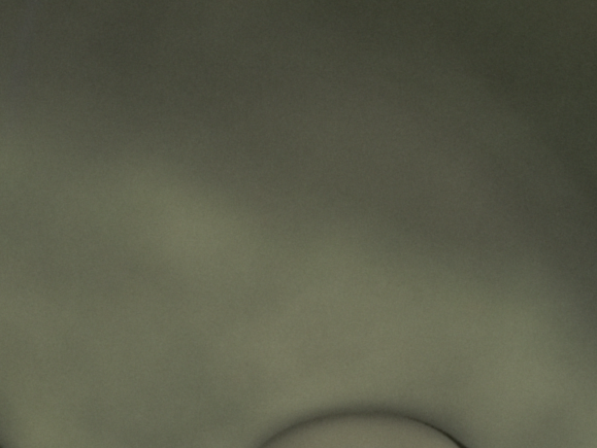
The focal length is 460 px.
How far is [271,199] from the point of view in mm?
85

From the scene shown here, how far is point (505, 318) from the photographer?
8.9 cm

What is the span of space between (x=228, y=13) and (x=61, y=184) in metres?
0.047

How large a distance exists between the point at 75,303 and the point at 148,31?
60 mm

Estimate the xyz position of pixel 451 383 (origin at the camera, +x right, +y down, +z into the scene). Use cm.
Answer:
(3.4, 3.5, 9.5)

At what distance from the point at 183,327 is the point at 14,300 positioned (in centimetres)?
4.5

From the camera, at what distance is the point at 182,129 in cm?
8.2

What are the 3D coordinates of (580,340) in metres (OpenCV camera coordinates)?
(0.065, 0.026, 0.090)

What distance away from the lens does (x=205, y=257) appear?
0.089 m

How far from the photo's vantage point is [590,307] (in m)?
0.087

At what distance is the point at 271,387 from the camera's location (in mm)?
98

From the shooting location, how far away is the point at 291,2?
0.245 feet

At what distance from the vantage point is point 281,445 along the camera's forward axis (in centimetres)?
9.4

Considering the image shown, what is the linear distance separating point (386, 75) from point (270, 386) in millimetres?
69

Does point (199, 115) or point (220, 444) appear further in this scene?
point (220, 444)

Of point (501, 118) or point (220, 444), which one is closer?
point (501, 118)

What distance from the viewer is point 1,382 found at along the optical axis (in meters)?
0.105

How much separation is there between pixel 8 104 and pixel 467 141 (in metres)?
0.092

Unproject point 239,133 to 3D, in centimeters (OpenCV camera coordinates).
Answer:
(-1.1, -1.6, 8.2)

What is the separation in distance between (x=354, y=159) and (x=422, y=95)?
0.017 metres
